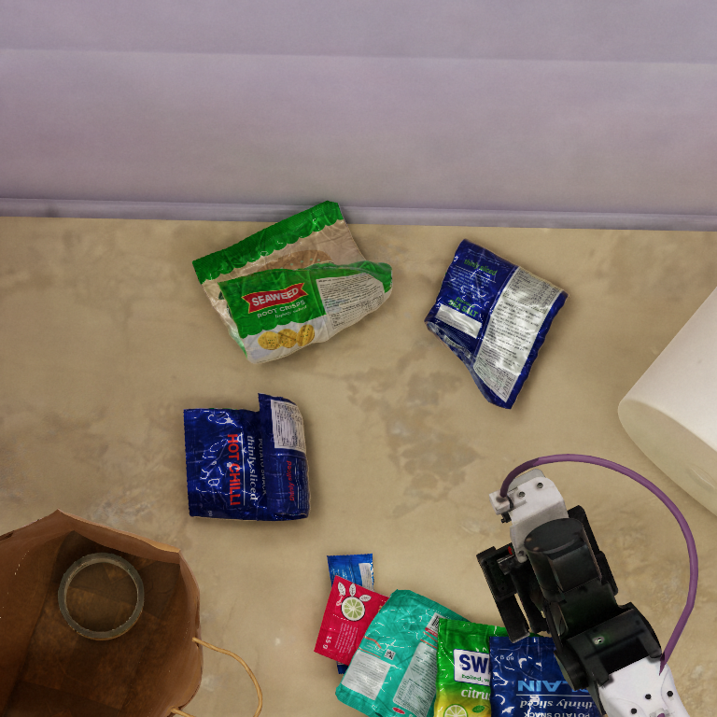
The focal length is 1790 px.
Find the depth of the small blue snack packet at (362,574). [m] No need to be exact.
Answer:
1.9
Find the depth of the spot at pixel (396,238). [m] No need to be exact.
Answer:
2.0
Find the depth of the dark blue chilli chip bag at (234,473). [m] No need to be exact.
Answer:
1.9
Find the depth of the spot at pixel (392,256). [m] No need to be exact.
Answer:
2.0
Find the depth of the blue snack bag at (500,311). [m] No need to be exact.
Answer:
2.0
